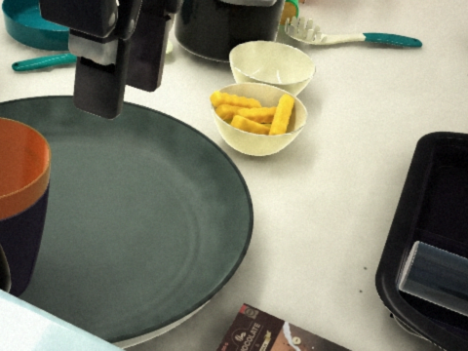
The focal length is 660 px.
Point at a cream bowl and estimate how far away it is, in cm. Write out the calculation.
Location: (281, 62)
Edge pixels: (229, 55), (313, 75)
Size in pixels = sqrt((313 - 229)^2 + (75 - 55)^2) = 86 px
True size ≈ 8.2 cm
Depth = focal length * true size / size in pixels = 660 * 8.2 / 86 = 62.9 cm
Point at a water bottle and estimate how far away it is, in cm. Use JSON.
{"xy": [458, 273], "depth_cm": 42.7}
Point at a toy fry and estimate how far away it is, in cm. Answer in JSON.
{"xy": [276, 125], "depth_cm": 54.4}
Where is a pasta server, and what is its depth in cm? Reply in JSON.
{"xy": [380, 37], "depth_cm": 75.4}
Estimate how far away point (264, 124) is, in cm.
56.6
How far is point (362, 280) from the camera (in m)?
0.464
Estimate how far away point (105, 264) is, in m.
0.441
